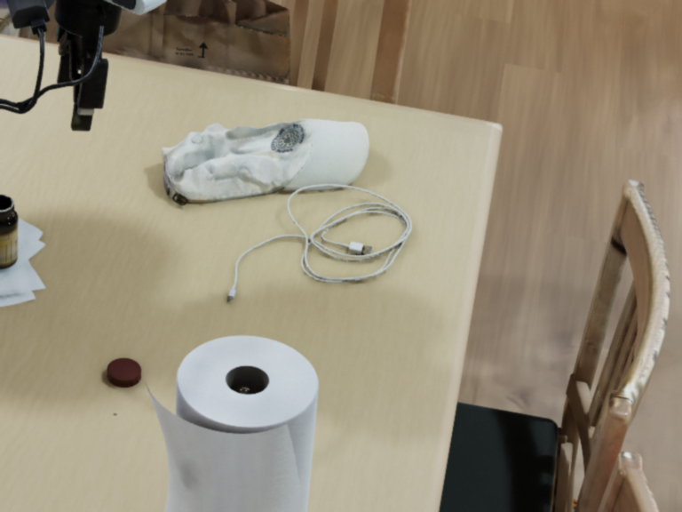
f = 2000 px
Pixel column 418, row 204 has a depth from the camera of 2.67 m.
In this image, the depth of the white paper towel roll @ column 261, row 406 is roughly 1.90 m.
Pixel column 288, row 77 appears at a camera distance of 2.87 m.
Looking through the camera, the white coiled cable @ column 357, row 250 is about 2.56 m away.
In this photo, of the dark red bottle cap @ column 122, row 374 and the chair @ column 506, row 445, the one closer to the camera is the dark red bottle cap.
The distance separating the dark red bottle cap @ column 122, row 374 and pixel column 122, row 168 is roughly 0.42 m.
